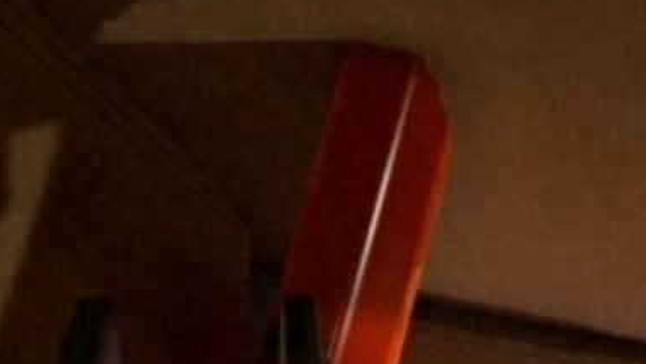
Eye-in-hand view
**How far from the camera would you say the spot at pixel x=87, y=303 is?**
16.4 cm, roughly.

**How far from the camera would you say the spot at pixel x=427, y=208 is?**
20.3 cm, roughly.

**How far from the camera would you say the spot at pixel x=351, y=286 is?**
18.1 cm, roughly.

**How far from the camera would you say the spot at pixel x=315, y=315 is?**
16.4 cm, roughly.

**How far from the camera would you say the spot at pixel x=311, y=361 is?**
14.9 cm, roughly.

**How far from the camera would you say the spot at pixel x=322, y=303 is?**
18.0 cm, roughly.

